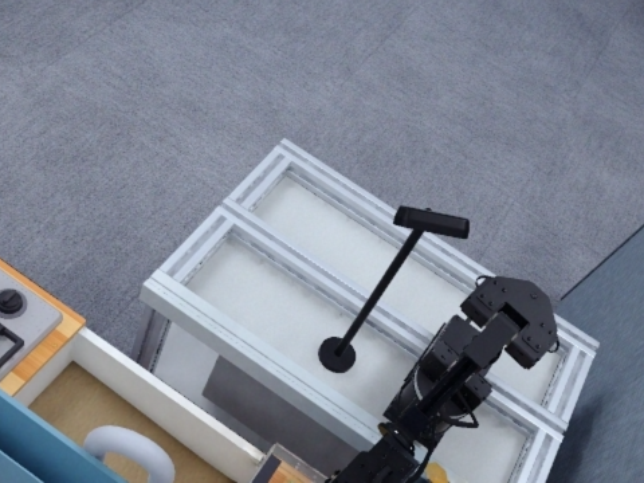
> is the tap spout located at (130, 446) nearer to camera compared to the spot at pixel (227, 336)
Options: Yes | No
Yes
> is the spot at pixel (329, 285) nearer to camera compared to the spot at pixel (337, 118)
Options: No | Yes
Yes
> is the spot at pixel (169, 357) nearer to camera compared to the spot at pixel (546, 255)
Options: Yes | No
Yes
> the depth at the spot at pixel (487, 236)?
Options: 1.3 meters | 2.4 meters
2.4 meters
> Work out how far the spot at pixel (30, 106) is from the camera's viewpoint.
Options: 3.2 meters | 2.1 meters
2.1 meters
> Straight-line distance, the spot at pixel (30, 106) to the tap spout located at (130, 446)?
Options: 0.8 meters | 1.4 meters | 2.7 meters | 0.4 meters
1.4 meters
